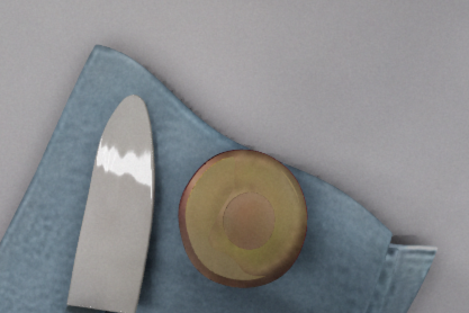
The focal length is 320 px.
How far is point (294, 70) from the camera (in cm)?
13.6
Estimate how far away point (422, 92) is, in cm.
13.6
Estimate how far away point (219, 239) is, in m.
0.099
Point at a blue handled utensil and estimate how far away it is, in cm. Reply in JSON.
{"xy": [102, 244], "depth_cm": 12.2}
